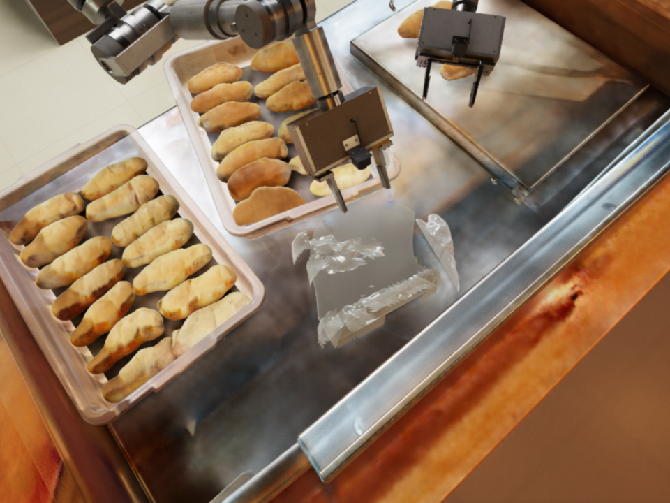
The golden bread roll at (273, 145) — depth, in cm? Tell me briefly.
Approximately 91.9 centimeters.
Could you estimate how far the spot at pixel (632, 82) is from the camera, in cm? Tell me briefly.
I'd estimate 99.1 centimeters.
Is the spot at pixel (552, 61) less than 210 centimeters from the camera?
Yes
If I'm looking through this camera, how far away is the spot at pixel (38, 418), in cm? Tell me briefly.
It's about 60.2 centimeters away.
